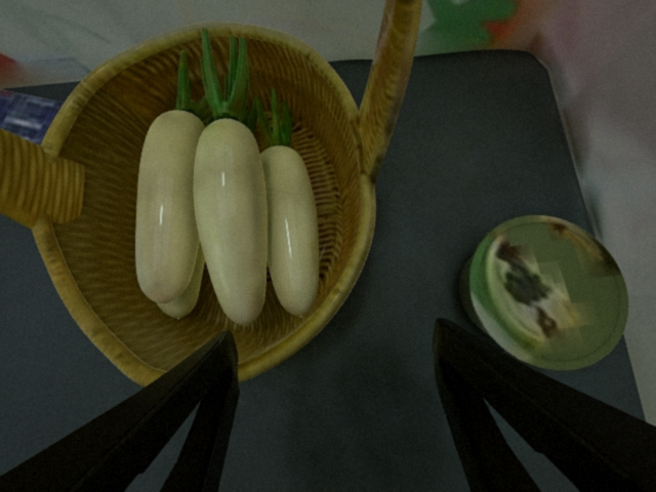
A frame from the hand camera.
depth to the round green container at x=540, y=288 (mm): 205
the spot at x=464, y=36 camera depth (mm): 293
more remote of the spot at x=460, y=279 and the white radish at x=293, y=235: spot at x=460, y=279
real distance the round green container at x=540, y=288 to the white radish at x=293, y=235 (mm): 190
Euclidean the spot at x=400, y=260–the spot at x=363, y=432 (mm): 152
